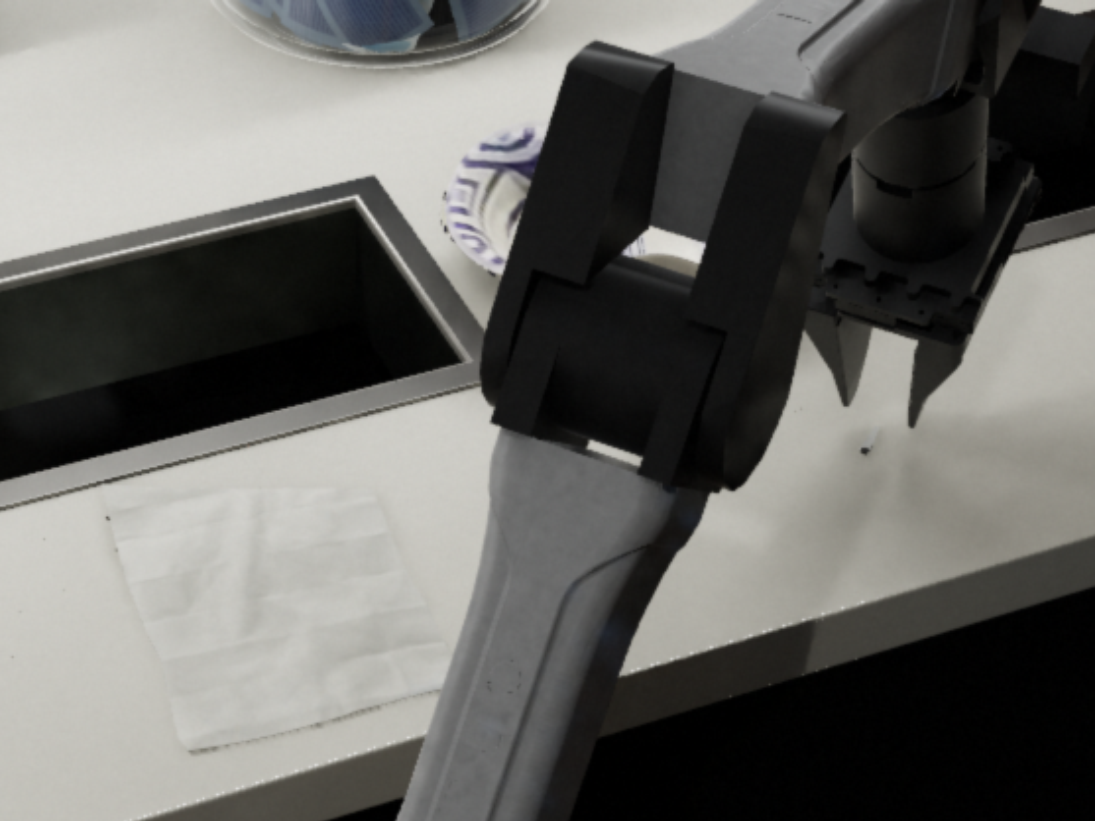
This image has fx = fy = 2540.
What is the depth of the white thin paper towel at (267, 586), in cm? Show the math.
Actual size ≈ 12.2 cm
Opposite edges: (141, 623), (396, 550)
Size in pixels = √((396 − 141)² + (623 − 550)²) = 265 px
Distance from the camera = focal length × actual size / size in pixels = 2540 × 12.2 / 265 = 116.9 cm
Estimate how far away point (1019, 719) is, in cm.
135.4
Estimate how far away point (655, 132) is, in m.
0.833
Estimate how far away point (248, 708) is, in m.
1.089
